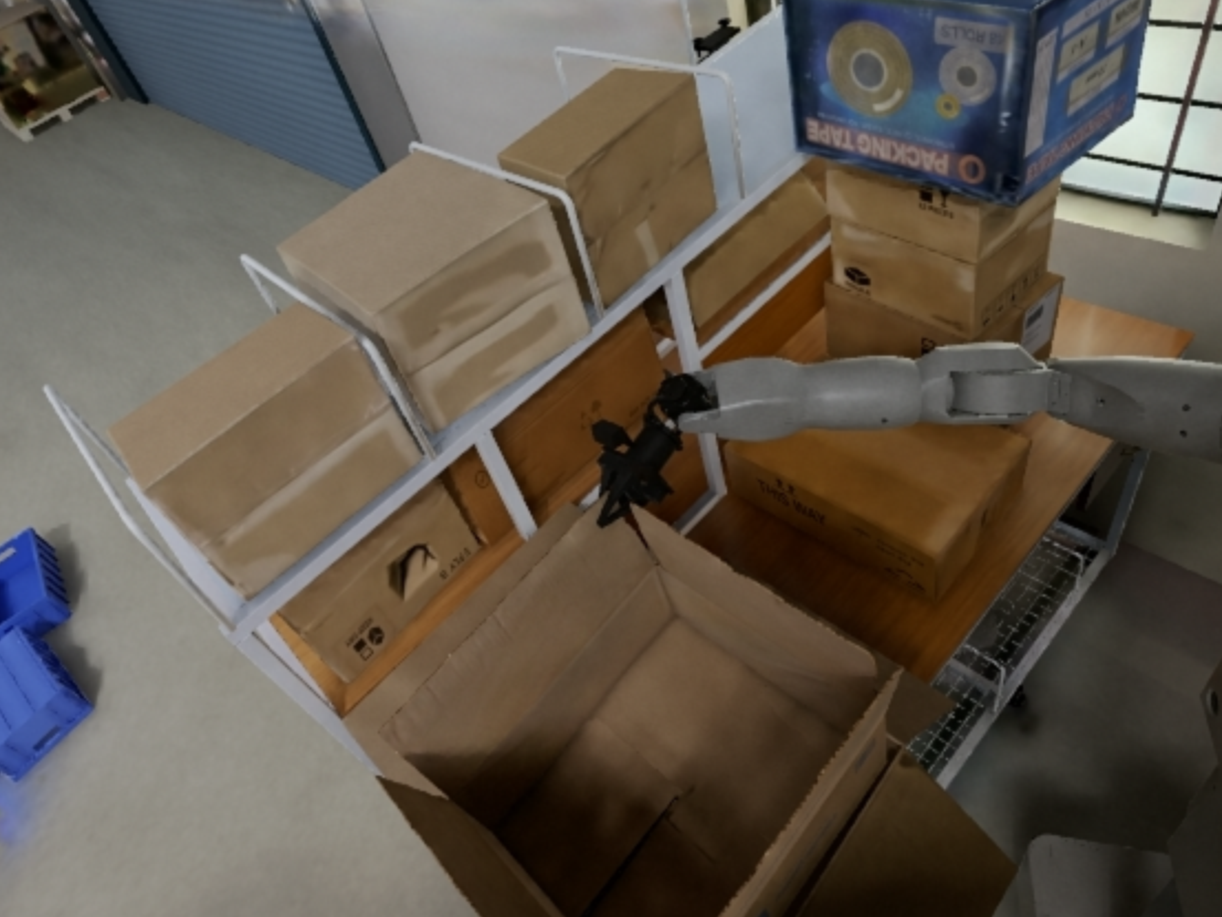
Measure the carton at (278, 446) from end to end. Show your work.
Actual span: about 30.1 cm
Opposite edges: (169, 521), (377, 379)
Apparent span = sqrt((377 - 169)^2 + (521 - 379)^2) = 252 px
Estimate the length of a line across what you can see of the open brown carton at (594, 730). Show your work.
Actual span: about 51.1 cm
Opposite edges: (463, 640), (808, 876)
Apparent span = sqrt((808 - 463)^2 + (876 - 640)^2) = 418 px
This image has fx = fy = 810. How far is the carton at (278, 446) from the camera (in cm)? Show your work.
Depth = focal length * actual span / apparent span = 810 * 30.1 / 252 = 96.8 cm
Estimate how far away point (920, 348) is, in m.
1.575
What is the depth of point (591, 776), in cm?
121.8
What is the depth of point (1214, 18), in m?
1.530
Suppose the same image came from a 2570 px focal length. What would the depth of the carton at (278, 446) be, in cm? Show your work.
Depth = focal length * actual span / apparent span = 2570 * 30.1 / 252 = 307.0 cm
